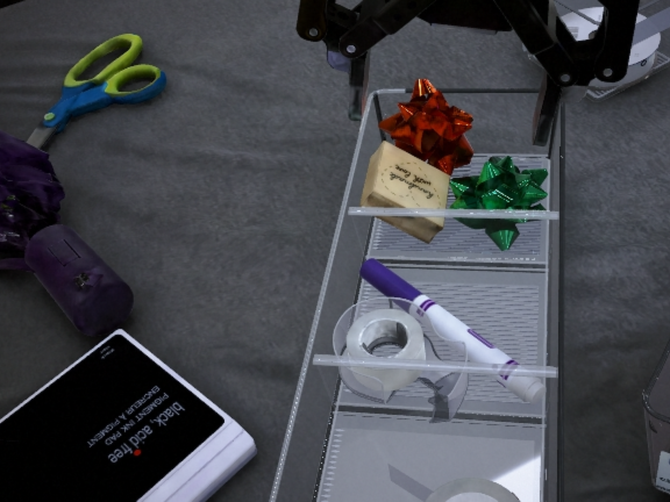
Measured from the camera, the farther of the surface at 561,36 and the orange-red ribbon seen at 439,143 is the orange-red ribbon seen at 439,143.
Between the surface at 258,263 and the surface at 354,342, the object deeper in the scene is the surface at 258,263.
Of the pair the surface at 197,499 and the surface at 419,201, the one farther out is the surface at 419,201.
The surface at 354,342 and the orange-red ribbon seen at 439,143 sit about 6.9 in from each other.
